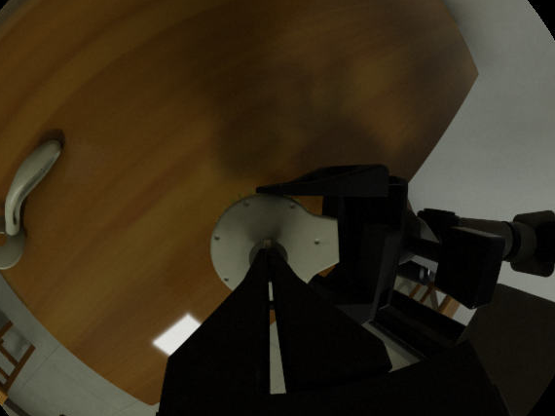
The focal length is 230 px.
Question: Should you shift left or right to be lined up with the white handled utensil?
Answer: left

Question: In the gripper's frame of reference, is the white handled utensil up or down from the jaws' axis, and how much? Measure in cm.
Answer: up: 5.1 cm

Question: If the gripper moves 14 cm in the direction it points, is it still short of the white handled utensil, or not?
Answer: no

